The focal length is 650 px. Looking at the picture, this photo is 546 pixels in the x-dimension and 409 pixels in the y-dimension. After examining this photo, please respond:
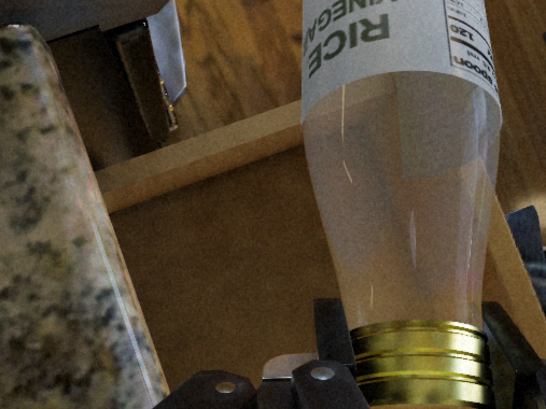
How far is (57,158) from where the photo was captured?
0.25m

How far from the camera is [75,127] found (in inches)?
10.58

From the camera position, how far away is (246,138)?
340mm

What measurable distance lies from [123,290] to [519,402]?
0.522ft

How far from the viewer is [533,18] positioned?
4.085 ft

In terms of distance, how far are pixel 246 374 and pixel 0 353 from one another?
19.6 cm

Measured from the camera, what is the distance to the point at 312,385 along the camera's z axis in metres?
0.12

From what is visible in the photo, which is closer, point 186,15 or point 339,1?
point 339,1

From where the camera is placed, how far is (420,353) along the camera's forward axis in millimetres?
138

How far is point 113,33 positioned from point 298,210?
6.51 inches

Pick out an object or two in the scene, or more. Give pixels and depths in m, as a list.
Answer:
- clear vinegar bottle (428, 84): 0.158 m

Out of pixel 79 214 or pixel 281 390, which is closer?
pixel 281 390

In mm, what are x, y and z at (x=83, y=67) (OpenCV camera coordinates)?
(-99, -72, 341)

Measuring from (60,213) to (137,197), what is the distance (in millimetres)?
143

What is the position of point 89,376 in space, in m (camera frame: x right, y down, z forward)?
(-0.068, 0.063, 0.240)

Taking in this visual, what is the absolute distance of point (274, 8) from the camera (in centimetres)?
120.0

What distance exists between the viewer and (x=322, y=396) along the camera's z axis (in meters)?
0.12
